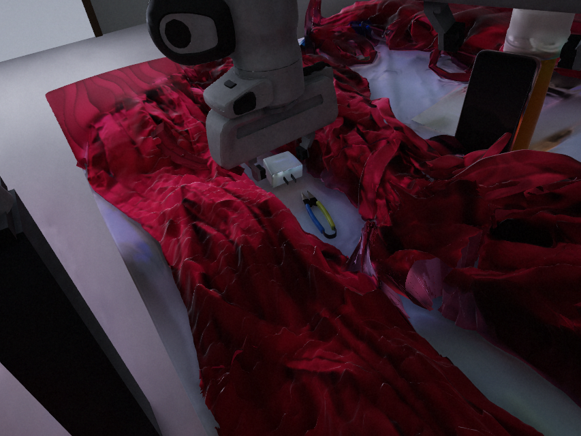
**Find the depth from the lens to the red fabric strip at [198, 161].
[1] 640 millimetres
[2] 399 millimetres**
[1]

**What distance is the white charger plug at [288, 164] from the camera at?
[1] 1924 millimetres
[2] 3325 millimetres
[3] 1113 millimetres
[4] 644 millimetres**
[4]

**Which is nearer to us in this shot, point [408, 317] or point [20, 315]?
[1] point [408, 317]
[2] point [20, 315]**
[1]

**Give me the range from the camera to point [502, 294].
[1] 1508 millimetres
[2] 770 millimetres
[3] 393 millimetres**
[3]

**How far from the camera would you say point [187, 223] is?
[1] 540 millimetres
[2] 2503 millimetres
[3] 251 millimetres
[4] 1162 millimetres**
[1]

